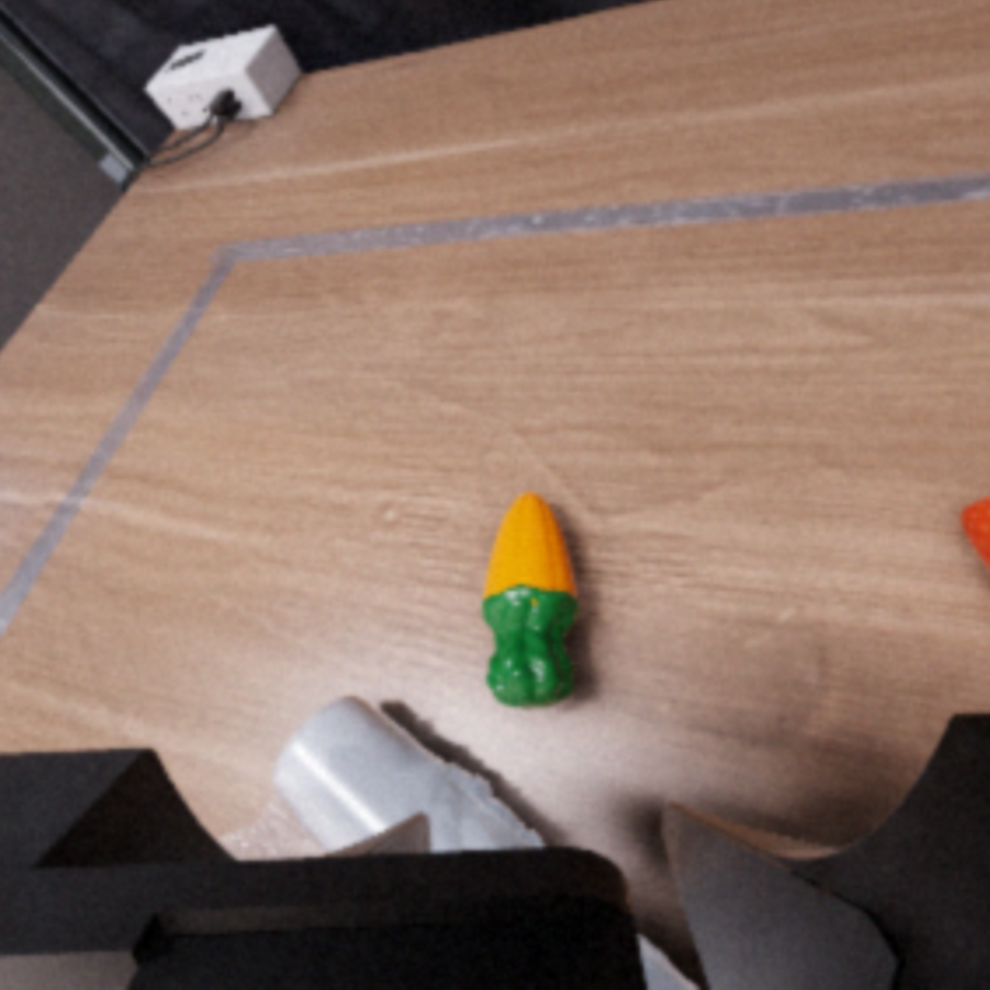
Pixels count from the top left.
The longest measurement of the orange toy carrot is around 8.9 centimetres.
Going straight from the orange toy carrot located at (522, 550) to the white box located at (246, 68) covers 58.0 centimetres.
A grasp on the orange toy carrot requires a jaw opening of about 3.6 centimetres.
